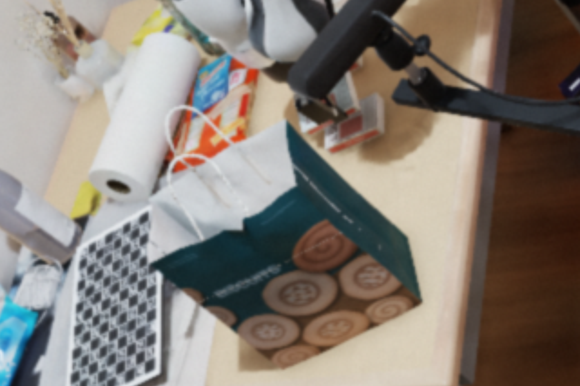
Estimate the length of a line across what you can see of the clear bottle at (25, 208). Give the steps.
Real size ≈ 8.0 cm
Edge pixels: (7, 234), (36, 193)
Apparent size = sqrt((36 - 7)^2 + (234 - 193)^2) = 50 px
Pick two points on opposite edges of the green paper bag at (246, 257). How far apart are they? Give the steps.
Real size ≈ 23.1 cm
Edge pixels: (200, 306), (333, 169)
Apparent size = sqrt((333 - 200)^2 + (306 - 169)^2) = 191 px
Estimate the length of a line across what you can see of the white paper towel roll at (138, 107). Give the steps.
Real size ≈ 29.6 cm
Edge pixels: (106, 195), (167, 32)
Apparent size = sqrt((167 - 106)^2 + (195 - 32)^2) = 174 px
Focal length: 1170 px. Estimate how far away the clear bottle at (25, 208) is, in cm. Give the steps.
Distance = focal length * real size / apparent size = 1170 * 8.0 / 50 = 187.2 cm
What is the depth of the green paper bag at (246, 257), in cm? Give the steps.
Distance = focal length * real size / apparent size = 1170 * 23.1 / 191 = 141.5 cm
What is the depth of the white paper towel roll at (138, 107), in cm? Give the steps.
Distance = focal length * real size / apparent size = 1170 * 29.6 / 174 = 199.0 cm
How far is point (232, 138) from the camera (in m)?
1.831
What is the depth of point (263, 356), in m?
1.549
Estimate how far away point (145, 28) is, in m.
2.173
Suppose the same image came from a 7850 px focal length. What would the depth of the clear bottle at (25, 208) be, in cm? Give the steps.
Distance = focal length * real size / apparent size = 7850 * 8.0 / 50 = 1256.0 cm
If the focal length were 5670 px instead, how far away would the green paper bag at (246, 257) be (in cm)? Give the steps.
Distance = focal length * real size / apparent size = 5670 * 23.1 / 191 = 685.7 cm
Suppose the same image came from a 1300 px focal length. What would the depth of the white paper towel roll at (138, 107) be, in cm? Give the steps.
Distance = focal length * real size / apparent size = 1300 * 29.6 / 174 = 221.1 cm
